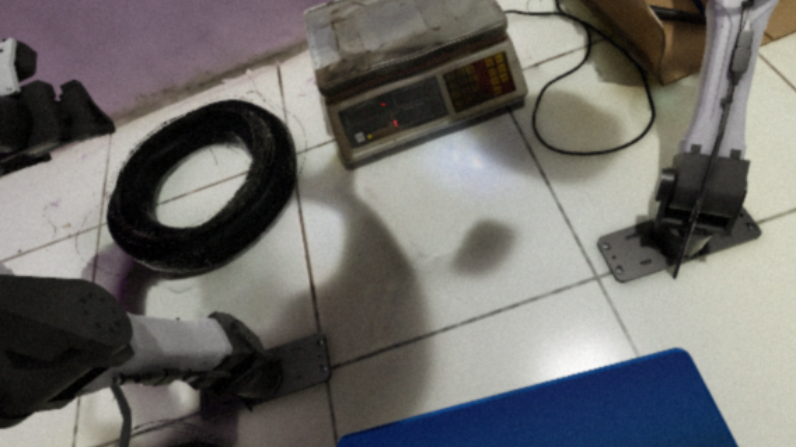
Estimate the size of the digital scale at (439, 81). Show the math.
Physical size ≈ 33.9 cm
Edge pixels: (332, 131), (519, 62)
Apparent size = sqrt((519 - 332)^2 + (131 - 62)^2) = 199 px
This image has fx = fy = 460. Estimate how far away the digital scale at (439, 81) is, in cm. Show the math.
Depth = focal length * physical size / apparent size = 460 * 33.9 / 199 = 78.4 cm
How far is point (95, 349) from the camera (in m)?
0.325
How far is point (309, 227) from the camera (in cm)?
78.9
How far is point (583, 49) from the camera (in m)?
0.842
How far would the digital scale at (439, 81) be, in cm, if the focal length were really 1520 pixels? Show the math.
Depth = focal length * physical size / apparent size = 1520 * 33.9 / 199 = 258.9 cm
